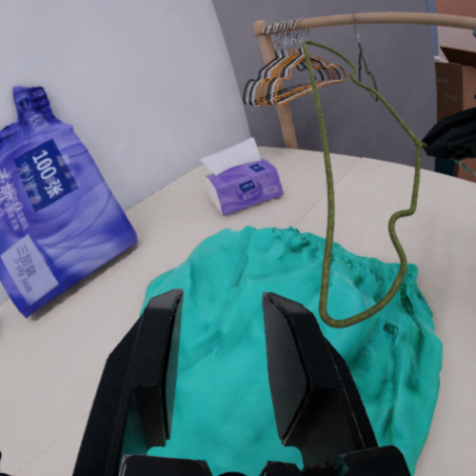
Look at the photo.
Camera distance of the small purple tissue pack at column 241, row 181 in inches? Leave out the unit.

19.4

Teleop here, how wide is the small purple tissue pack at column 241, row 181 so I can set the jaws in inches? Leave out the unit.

4.9

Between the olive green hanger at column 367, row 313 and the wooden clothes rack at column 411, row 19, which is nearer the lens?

olive green hanger

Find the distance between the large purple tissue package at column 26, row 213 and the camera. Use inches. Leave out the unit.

16.1

